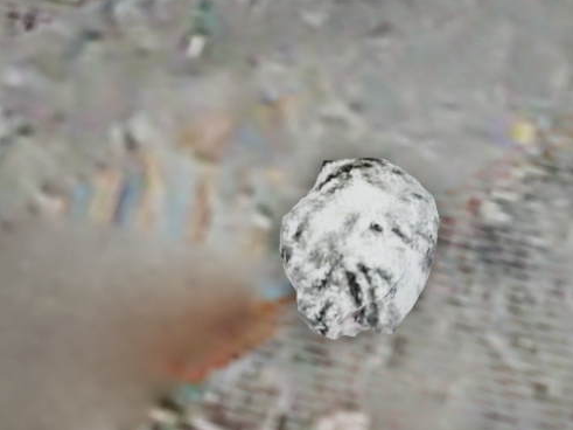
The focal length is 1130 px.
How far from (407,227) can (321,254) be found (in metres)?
0.019

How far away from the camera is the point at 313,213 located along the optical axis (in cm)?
24.4

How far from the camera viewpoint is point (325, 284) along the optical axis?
0.236 m

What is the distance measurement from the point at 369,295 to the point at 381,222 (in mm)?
16

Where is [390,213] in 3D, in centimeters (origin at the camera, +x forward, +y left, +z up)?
(24.0, -2.2, 0.0)

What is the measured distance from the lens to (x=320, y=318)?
237 mm

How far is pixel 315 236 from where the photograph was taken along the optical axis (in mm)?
241

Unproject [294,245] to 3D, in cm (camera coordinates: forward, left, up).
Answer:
(24.3, -0.2, -0.7)

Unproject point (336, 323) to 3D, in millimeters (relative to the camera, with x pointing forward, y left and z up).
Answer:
(237, -10, -23)

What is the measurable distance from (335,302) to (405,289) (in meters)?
0.016

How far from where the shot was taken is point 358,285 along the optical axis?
23.4 centimetres

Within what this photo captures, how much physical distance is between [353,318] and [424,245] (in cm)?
2.2

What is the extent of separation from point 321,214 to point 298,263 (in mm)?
12

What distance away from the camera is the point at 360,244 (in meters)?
0.237

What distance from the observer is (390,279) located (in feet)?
0.775

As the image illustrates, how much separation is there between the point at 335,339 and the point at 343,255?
0.76 inches

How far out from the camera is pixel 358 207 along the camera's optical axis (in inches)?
9.44

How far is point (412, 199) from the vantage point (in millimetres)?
244
